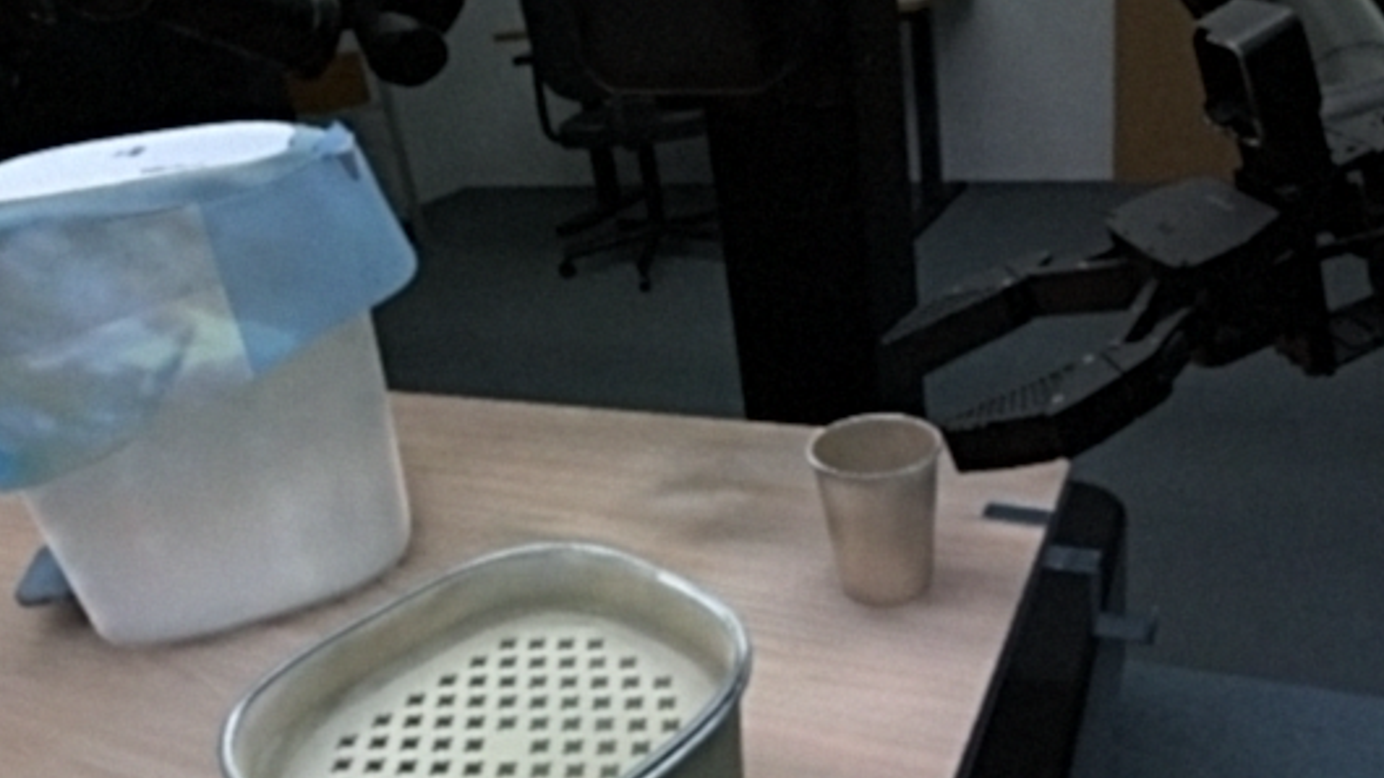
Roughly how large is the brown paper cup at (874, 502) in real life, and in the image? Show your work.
Real span: about 10.2 cm
Opposite edges: (874, 415), (874, 608)
Apparent span = 608 - 415 = 193 px
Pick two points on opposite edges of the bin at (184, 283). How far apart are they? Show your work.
Real span: about 27.5 cm
Opposite edges: (113, 138), (236, 628)
Apparent span = sqrt((236 - 113)^2 + (628 - 138)^2) = 505 px
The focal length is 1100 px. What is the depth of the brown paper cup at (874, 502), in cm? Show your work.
Distance = focal length * real span / apparent span = 1100 * 10.2 / 193 = 58.1 cm
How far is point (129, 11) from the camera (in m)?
0.883
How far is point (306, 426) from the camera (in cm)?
59.3
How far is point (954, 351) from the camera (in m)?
0.551
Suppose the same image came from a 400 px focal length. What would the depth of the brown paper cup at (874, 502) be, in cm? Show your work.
Distance = focal length * real span / apparent span = 400 * 10.2 / 193 = 21.1 cm
